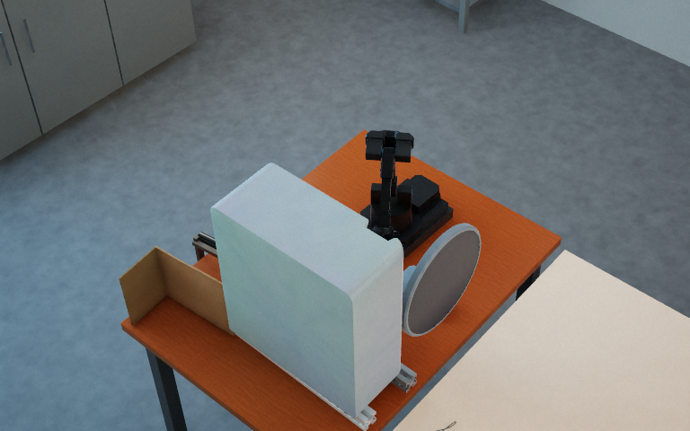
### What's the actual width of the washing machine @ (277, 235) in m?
Close to 0.50 metres.

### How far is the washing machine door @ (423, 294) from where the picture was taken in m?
Its depth is about 2.23 metres.

